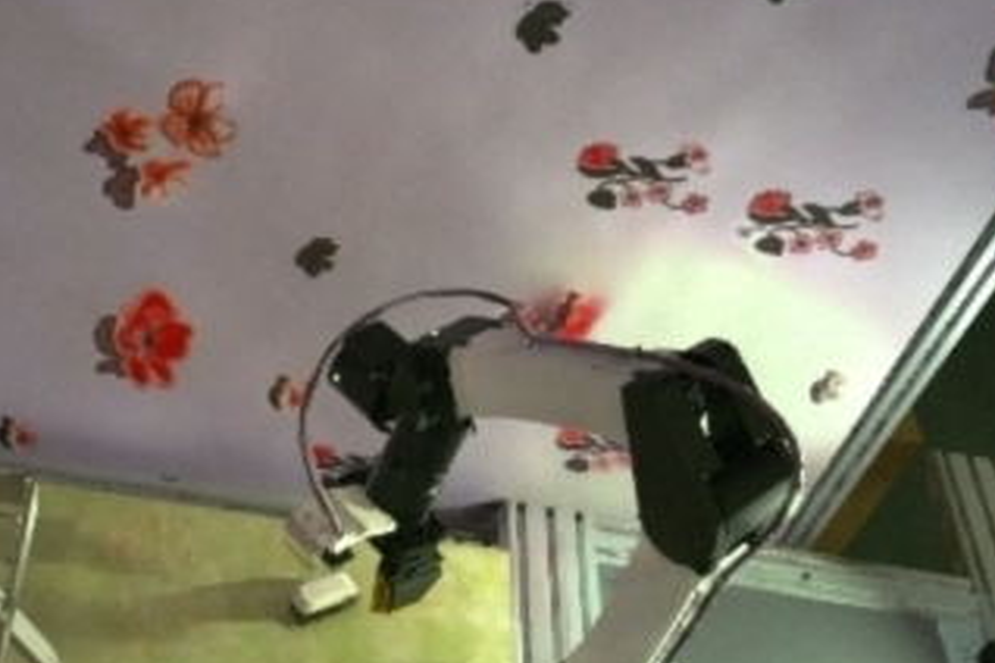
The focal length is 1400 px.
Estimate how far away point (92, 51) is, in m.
1.038
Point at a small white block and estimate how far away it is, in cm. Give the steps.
Pixel: (317, 602)
Edge pixels: (291, 612), (353, 581)
Apparent size = sqrt((353 - 291)**2 + (612 - 581)**2) = 69 px
Physical size ~ 6.2 cm
Distance = focal length * physical size / apparent size = 1400 * 6.2 / 69 = 125.8 cm
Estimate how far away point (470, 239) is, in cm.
116.4
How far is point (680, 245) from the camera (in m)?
1.161
